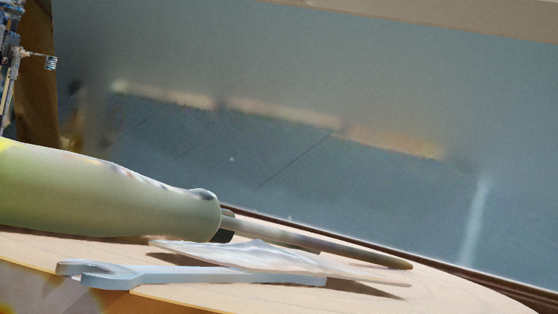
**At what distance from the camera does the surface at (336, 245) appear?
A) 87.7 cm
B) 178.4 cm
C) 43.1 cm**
C)

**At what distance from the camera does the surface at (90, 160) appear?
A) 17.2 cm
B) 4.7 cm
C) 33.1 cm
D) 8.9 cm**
C)

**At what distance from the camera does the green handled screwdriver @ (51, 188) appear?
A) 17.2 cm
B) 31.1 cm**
B)

